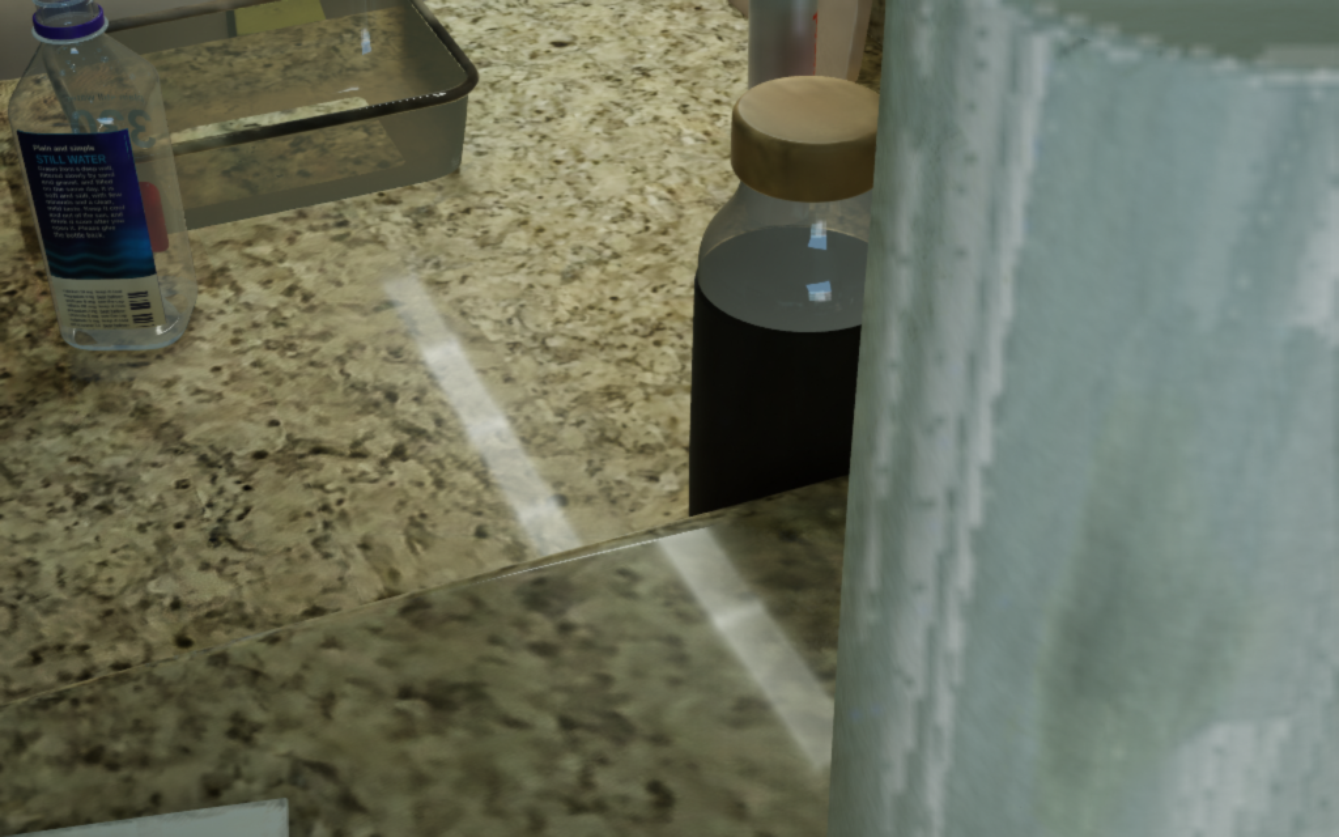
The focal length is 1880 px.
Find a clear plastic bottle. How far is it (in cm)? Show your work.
Location: (96, 277)
Edge pixels: (25, 187), (174, 159)
Apparent size = √((174 − 25)² + (187 − 159)²) = 152 px
Actual size ≈ 6.9 cm
Depth = focal length × actual size ÷ apparent size = 1880 × 6.9 ÷ 152 = 85.3 cm
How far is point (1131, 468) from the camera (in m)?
0.304
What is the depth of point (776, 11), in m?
0.916
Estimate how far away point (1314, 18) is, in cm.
27.1
